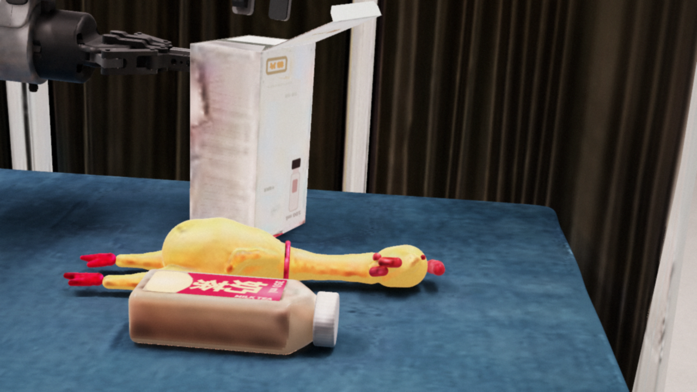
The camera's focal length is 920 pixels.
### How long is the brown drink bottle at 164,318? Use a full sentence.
The true length of the brown drink bottle at 164,318, not its pixel size, is 14.3 cm.

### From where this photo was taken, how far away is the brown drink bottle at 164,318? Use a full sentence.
In this image, the depth of the brown drink bottle at 164,318 is roughly 70.9 cm.

